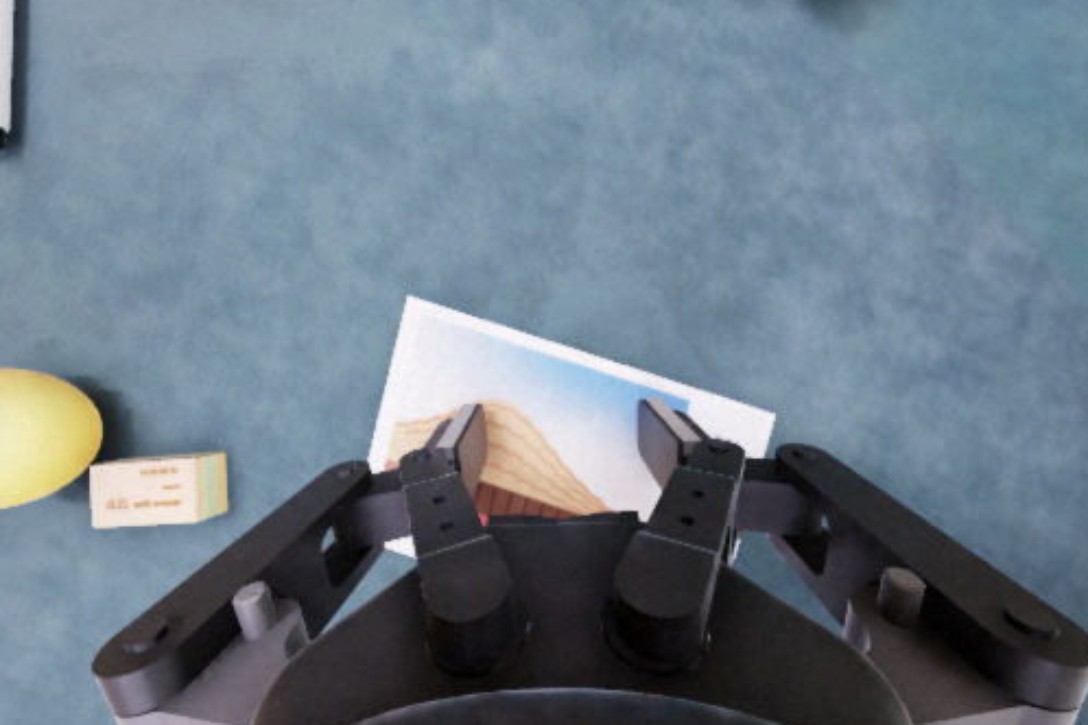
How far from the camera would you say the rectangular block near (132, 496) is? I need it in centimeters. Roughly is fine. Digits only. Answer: 16
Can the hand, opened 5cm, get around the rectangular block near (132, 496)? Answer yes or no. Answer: Yes
